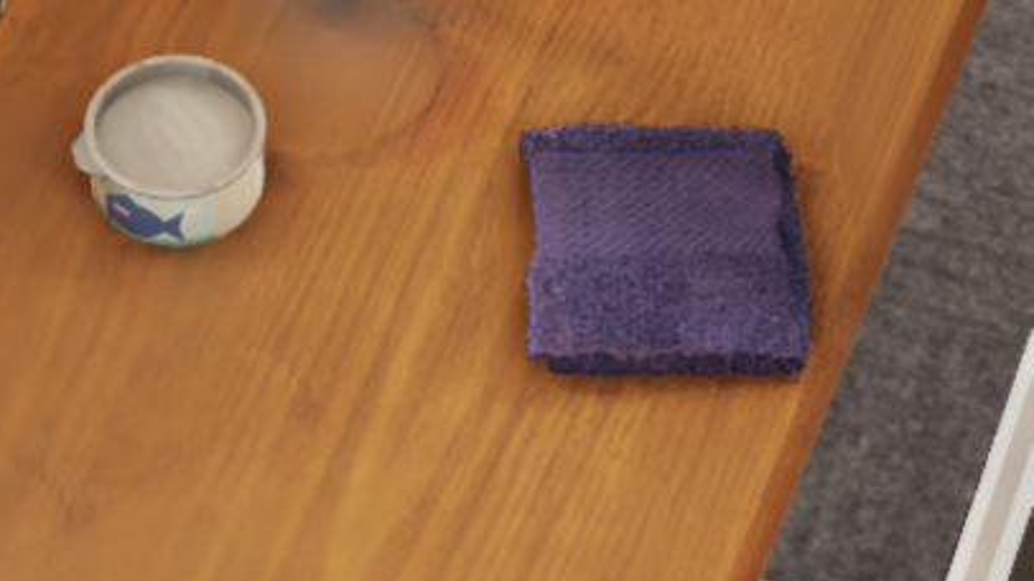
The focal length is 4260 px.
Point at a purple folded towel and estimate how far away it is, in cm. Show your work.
Position in the image: (655, 291)
Edges: (534, 251), (804, 246)
Apparent span = sqrt((804 - 534)^2 + (251 - 246)^2) = 270 px
Actual span: about 10.0 cm
Distance from the camera = focal length * actual span / apparent span = 4260 * 10.0 / 270 = 157.8 cm
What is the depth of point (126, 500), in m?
1.516
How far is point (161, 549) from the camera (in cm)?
150.5
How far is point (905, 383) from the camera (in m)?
2.415
